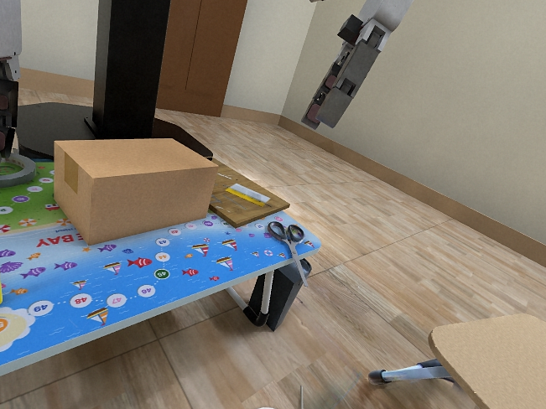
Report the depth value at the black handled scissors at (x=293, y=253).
523 mm
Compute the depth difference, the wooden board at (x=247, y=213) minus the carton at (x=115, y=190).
211 mm
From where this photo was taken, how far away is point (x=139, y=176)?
395 mm
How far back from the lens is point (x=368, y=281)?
1071 mm
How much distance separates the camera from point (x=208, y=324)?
691 mm
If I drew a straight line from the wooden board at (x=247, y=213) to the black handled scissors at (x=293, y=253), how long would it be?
133 mm
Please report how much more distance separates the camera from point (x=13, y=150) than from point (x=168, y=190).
398 mm
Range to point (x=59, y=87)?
1857 mm
